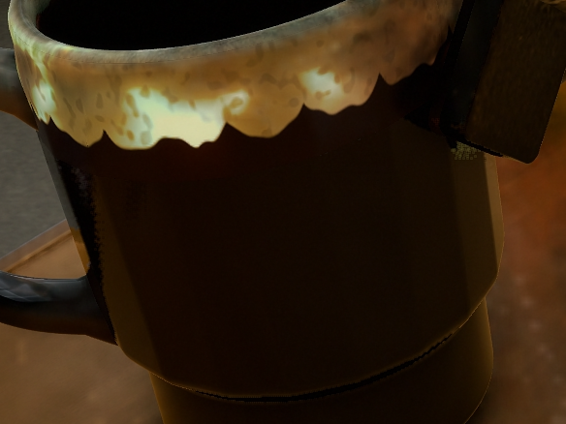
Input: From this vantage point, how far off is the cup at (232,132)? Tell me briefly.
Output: It's roughly 22.7 cm from the lens.
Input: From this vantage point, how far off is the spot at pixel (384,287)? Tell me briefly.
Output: It's roughly 24.7 cm from the lens.
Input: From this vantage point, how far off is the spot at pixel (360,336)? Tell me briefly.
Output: It's roughly 24.9 cm from the lens.
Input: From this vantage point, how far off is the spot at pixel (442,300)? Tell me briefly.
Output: It's roughly 25.5 cm from the lens.
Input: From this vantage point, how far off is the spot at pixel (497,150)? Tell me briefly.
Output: It's roughly 24.0 cm from the lens.
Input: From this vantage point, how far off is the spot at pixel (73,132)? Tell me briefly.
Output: It's roughly 23.9 cm from the lens.
